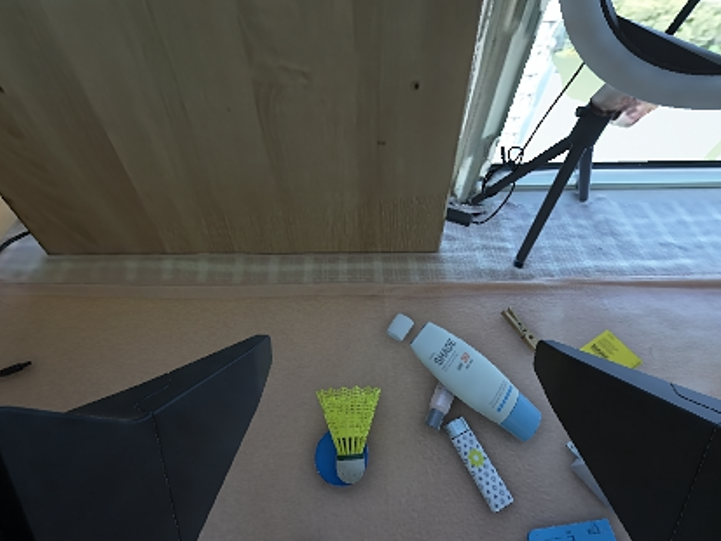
The segment joining the yellow shuttlecock at (344, 468) and the white patterned cylinder at (486, 480) has a length of 14 cm.
The white sunscreen bottle at (453, 358) and the ring light at (646, 74) are 32 cm apart.
Of the two, the white sunscreen bottle at (453, 358) and the yellow shuttlecock at (344, 468), the farther is the white sunscreen bottle.
The white patterned cylinder at (486, 480) is at a depth of 31 cm.
The actual distance between the point at (648, 473) and the point at (77, 325) is close to 56 cm.
